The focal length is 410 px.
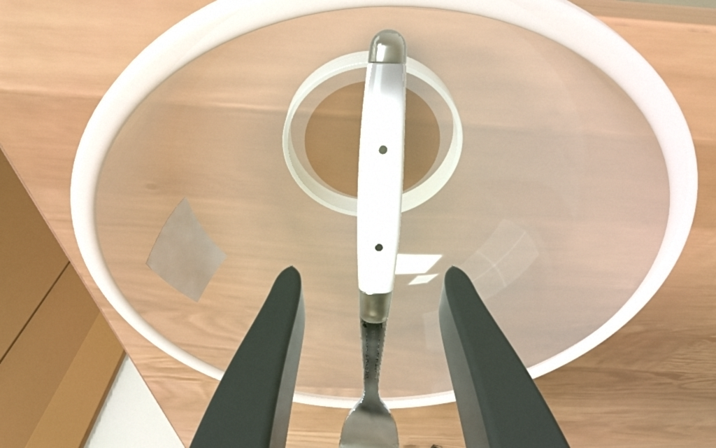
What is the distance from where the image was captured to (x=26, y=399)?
0.634 metres

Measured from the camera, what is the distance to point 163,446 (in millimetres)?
607

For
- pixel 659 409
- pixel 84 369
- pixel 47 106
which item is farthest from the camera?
pixel 84 369

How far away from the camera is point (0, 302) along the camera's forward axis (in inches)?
29.47

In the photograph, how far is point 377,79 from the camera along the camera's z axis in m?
0.126

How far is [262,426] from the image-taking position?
3.34 inches

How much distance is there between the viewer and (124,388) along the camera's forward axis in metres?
0.664

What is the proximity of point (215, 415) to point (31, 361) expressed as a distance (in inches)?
31.75

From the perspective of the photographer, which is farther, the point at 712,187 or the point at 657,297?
the point at 657,297

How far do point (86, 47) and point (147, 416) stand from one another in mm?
648

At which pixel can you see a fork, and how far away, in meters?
[372,234], 0.142 meters

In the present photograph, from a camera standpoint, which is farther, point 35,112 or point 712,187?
point 712,187

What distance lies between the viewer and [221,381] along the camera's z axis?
93 mm

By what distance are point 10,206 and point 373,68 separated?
3.729ft

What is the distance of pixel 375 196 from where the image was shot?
0.451ft

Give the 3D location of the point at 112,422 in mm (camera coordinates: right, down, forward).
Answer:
(-378, 305, 626)

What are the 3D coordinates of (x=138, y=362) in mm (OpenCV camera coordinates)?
(-170, 107, 315)
